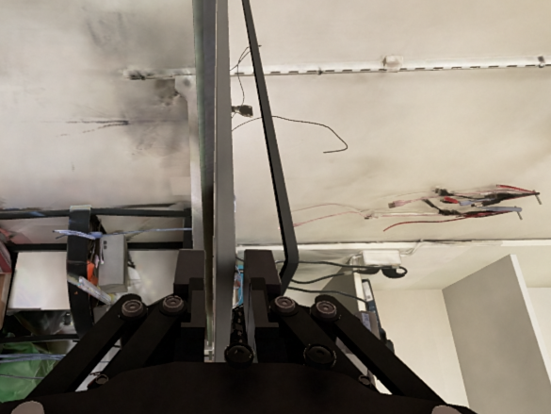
**Question:** I need to know: is the point at (176, 349) over 17 cm from the camera?
(A) Yes (B) No
**Answer:** (B)

**Question:** Please tell me the depth of the point at (352, 340) as seen from the camera.
(A) 11.1 cm (B) 20.7 cm
**Answer:** (A)

**Question:** I'd like the distance from the camera to the point at (229, 185).
(A) 33.5 cm (B) 7.6 cm (C) 16.0 cm
**Answer:** (C)

**Question:** hey which is further back, the point at (56, 199) or the point at (95, 55)
(A) the point at (95, 55) (B) the point at (56, 199)
**Answer:** (B)

